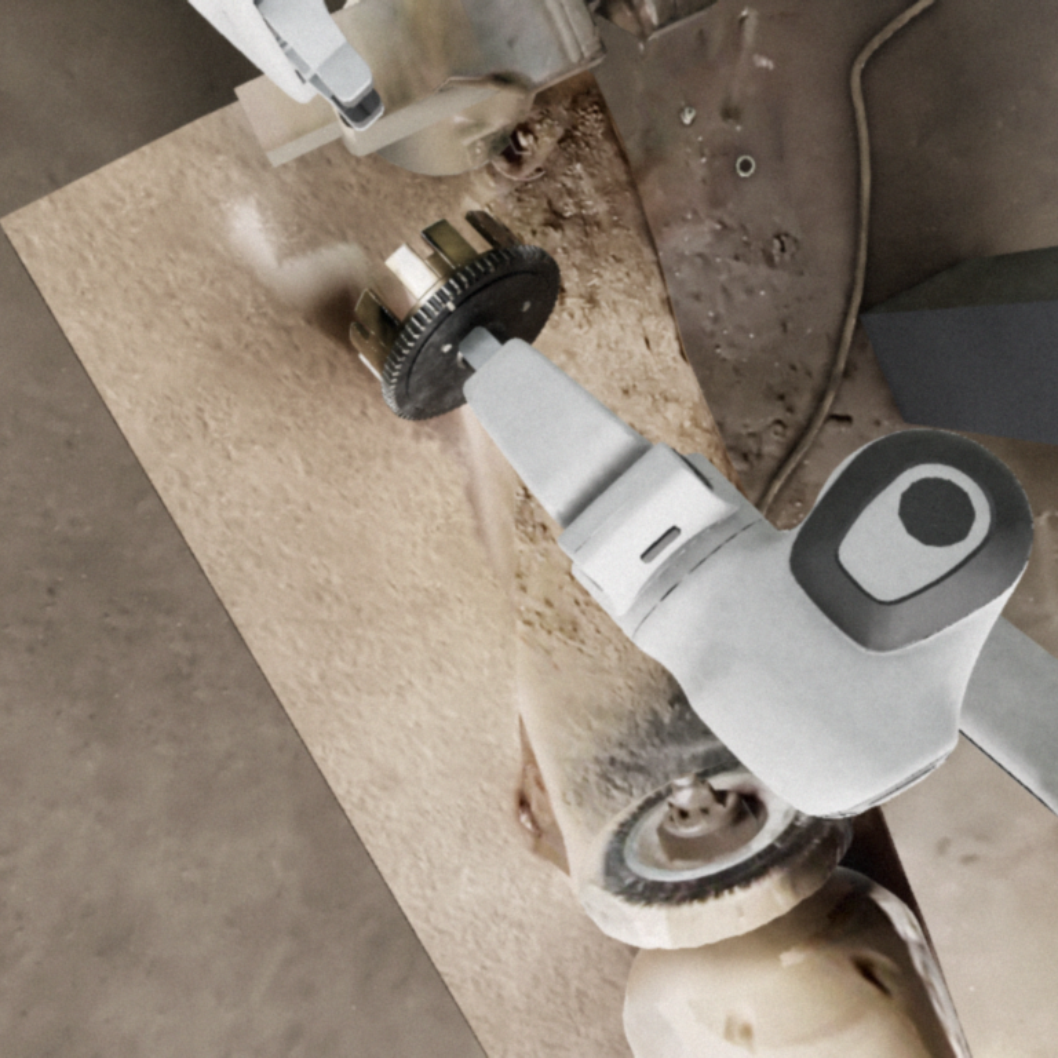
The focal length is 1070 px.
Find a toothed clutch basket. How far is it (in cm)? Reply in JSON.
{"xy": [489, 294], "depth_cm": 53.3}
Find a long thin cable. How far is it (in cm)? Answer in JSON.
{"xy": [853, 312], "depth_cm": 122.3}
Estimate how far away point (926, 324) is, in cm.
109.4
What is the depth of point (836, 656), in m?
0.463
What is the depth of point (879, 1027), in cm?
62.4
